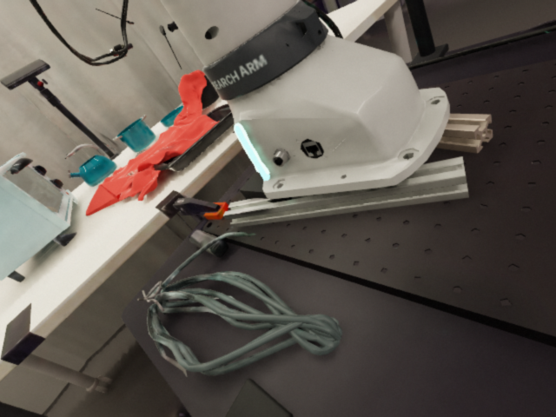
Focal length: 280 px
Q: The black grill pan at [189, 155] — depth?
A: approx. 24.6 inches
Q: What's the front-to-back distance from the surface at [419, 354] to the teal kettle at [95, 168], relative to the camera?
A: approx. 31.9 inches
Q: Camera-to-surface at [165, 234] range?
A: approx. 62.8 inches
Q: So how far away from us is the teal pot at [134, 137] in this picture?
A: approx. 39.6 inches
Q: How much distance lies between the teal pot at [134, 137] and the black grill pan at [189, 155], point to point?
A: approx. 20.4 inches
